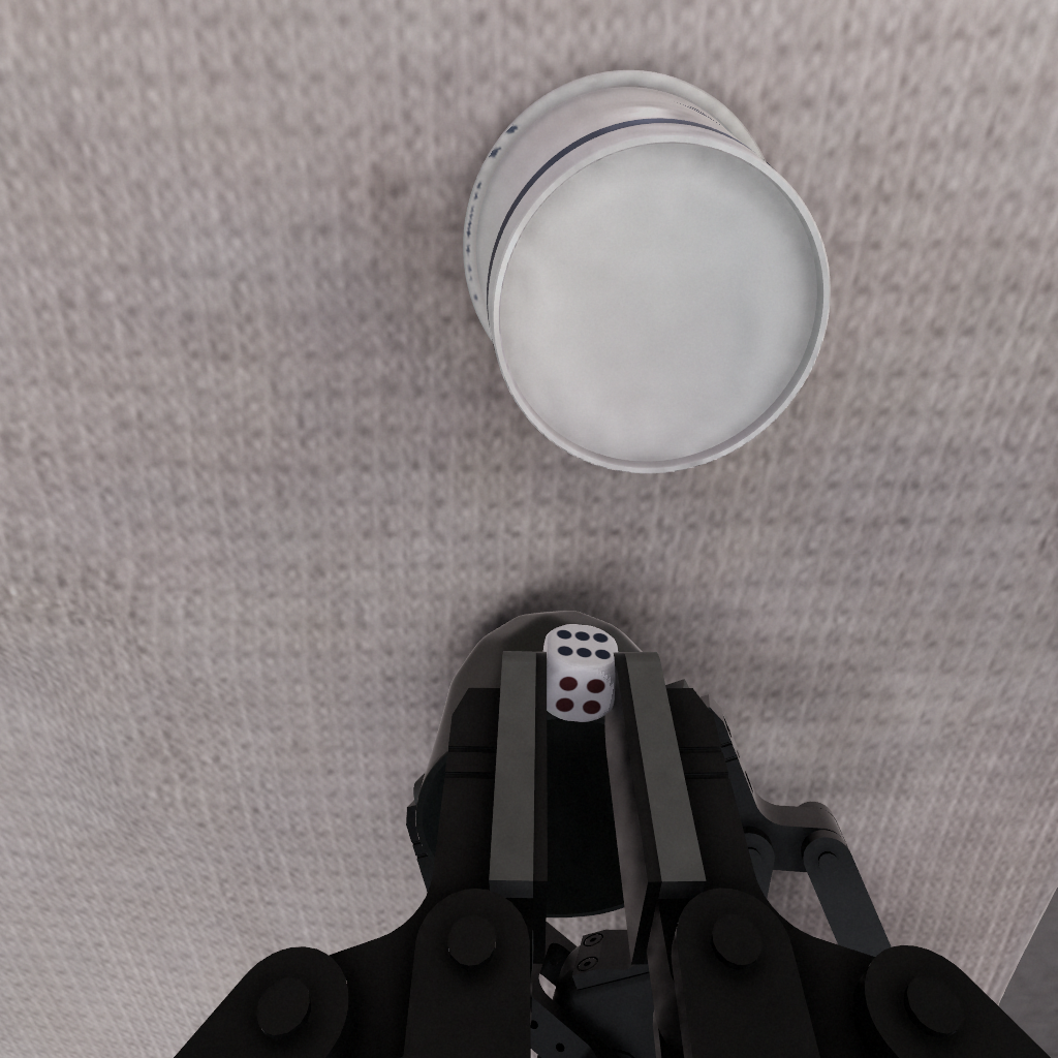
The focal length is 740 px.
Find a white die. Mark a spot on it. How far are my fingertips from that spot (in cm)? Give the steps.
Where the fingertips would meet: pixel (579, 725), depth ≈ 11.4 cm
White die: pixel (585, 679), depth ≈ 11.0 cm
Ahead = object depth - fingertip depth = 11.0 - 11.4 = -0.4 cm
Right of the fingertips ≈ 0.1 cm
Down from the fingertips ≈ -0.8 cm
Distance = sqrt(ahead^2 + right^2 + down^2) = sqrt((-0.4)^2 + 0.1^2 + (-0.8)^2) = 0.9 cm
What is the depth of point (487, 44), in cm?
17.3
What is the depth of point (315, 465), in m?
0.222
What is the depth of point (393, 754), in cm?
27.5
